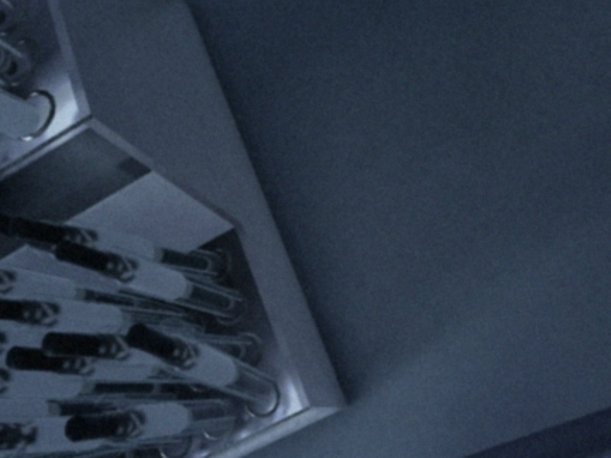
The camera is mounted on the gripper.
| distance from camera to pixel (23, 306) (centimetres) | 15.3 |
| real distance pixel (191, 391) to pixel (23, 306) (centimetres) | 8.6 |
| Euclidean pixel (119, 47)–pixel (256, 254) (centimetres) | 9.1 |
